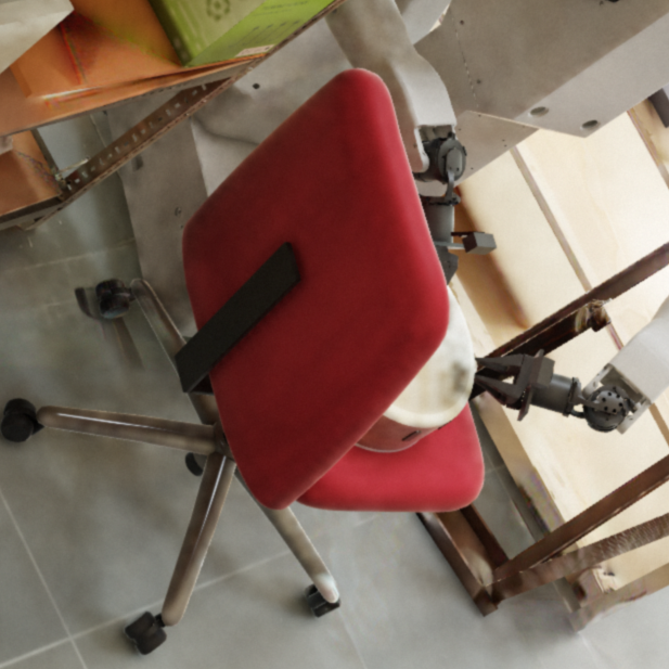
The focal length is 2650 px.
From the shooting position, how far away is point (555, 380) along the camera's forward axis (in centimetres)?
403.9

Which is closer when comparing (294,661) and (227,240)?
(227,240)

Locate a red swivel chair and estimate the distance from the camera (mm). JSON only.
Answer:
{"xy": [278, 348], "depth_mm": 3640}

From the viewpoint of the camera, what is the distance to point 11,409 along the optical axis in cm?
401.5

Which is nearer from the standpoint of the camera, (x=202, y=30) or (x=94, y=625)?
(x=202, y=30)

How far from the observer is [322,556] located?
4.397 m

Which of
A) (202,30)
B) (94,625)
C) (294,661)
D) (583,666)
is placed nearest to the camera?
(202,30)

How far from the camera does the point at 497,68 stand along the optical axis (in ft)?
13.198

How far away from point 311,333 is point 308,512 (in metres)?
0.909

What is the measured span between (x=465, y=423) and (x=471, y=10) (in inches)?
25.00

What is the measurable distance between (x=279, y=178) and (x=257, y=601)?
887 mm

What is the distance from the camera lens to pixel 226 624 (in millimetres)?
4174

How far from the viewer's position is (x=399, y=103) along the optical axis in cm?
384.4

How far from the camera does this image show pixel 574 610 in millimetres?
4789

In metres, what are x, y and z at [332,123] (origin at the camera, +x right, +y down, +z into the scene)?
(-0.003, -0.280, 3.513)

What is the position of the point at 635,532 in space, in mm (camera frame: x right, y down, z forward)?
(489, 322, 4302)

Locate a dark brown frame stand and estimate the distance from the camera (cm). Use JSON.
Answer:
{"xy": [487, 568], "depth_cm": 466.6}

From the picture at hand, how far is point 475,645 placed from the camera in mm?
4560

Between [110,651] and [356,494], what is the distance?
1.510 ft
